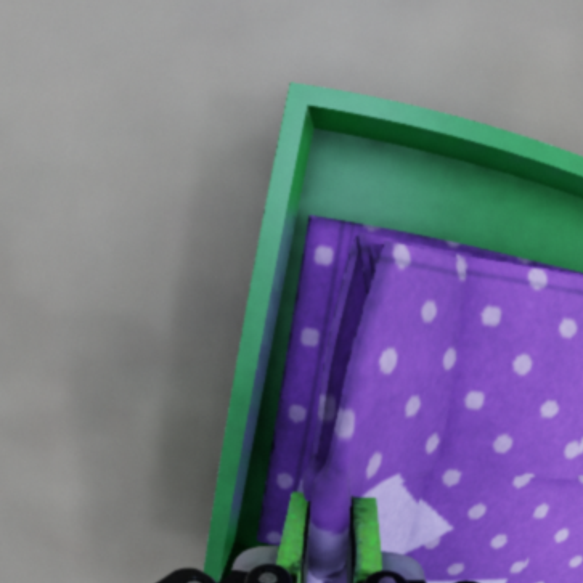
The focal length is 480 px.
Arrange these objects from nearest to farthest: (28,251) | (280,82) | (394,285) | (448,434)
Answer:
1. (394,285)
2. (448,434)
3. (280,82)
4. (28,251)

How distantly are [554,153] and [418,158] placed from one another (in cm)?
6.2

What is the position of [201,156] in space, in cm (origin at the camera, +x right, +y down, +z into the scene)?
(-4.2, -6.4, 21.6)

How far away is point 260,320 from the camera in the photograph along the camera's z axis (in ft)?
0.580

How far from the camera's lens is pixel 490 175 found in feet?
0.650

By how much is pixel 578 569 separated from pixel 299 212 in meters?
0.240

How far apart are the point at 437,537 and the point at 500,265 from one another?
0.126 m

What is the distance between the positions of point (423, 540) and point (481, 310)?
0.109m

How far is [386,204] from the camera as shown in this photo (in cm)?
20.5

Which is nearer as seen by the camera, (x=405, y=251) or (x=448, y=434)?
(x=405, y=251)

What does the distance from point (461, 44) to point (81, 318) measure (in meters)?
0.234

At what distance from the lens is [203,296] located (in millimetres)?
223

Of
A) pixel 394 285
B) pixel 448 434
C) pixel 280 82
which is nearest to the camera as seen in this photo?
pixel 394 285

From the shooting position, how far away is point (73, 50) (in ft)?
0.708

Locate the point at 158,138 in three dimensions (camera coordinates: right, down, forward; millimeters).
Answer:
(-64, -75, 217)

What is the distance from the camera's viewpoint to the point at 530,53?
7.57 inches

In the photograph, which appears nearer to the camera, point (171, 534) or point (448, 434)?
point (448, 434)

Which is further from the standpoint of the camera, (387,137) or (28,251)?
(28,251)

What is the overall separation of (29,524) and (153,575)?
0.301ft

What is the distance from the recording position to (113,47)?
214 millimetres

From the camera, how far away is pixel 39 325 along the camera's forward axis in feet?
0.772

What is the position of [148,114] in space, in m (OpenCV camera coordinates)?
(-0.069, -0.088, 0.216)

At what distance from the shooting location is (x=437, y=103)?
201mm
